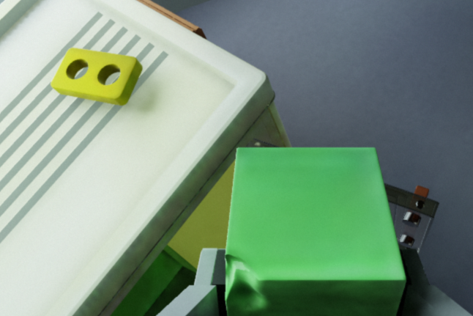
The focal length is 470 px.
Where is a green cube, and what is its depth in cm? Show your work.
Location: (283, 240)
Edges: (225, 254), (400, 254)
Size in the image = 400 - 225 = 175 px
Physical size ≈ 4.7 cm
Distance = focal length × physical size / size in the image = 470 × 4.7 / 175 = 12.6 cm
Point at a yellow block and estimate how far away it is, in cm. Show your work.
Location: (118, 92)
Edges: (92, 100), (101, 51)
Size in the image = √((101 - 92)² + (100 - 51)²) = 50 px
Physical size ≈ 2.7 cm
Distance = focal length × physical size / size in the image = 470 × 2.7 / 50 = 25.4 cm
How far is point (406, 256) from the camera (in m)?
0.145
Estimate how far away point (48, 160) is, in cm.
25.1
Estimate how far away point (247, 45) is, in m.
0.459
